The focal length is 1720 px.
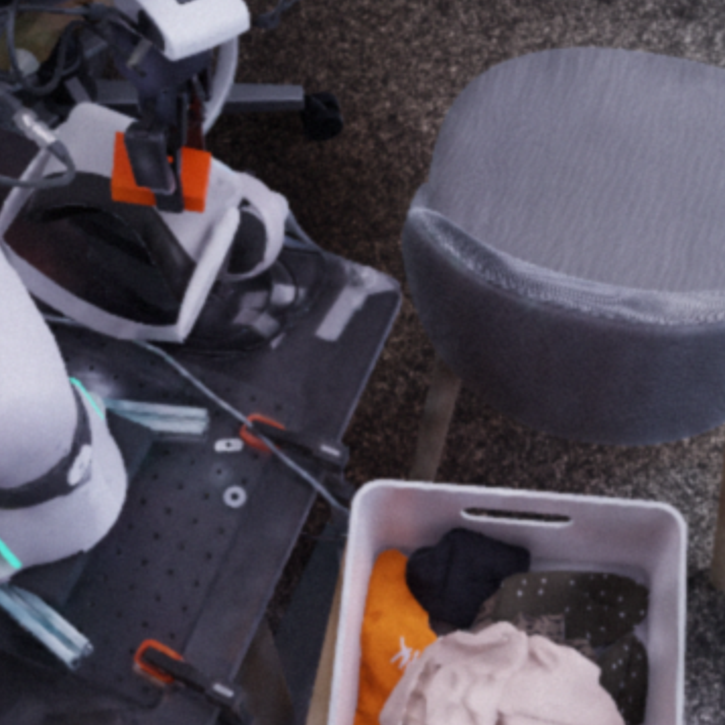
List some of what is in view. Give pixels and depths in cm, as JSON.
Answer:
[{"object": "black clothing", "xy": [455, 594], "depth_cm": 157.3}, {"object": "grey chair", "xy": [713, 277], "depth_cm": 196.4}, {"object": "light pink clothing", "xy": [453, 695], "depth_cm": 144.9}]

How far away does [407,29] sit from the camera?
276.0 centimetres

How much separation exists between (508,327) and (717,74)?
21.49 inches

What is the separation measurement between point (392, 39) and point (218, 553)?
1442mm

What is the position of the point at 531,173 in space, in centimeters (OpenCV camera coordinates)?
(19.8, -22.2, 202.6)

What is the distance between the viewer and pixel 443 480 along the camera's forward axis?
240.9 cm

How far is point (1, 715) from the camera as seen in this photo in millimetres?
1451

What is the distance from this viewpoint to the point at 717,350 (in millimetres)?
1661

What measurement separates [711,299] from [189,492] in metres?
0.50

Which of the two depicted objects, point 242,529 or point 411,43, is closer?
point 242,529

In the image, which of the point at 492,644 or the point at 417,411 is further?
the point at 417,411

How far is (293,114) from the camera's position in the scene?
2.69m

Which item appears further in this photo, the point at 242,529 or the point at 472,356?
the point at 472,356

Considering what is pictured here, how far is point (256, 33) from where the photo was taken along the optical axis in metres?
2.77

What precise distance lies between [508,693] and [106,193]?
0.54m

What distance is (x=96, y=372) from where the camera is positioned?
1.57 m

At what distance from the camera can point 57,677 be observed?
1.46 meters

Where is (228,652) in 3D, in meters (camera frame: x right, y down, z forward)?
(-0.114, 0.248, 1.467)
